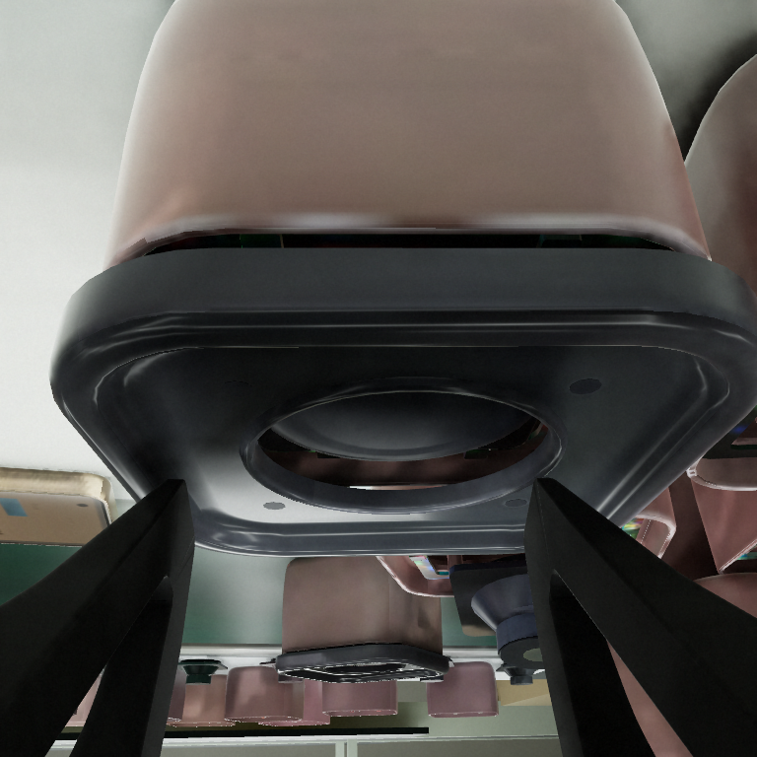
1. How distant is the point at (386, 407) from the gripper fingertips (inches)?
0.7
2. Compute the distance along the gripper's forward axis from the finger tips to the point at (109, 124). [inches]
2.3
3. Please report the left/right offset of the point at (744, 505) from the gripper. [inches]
4.4 to the right
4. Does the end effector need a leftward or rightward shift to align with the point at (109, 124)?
left
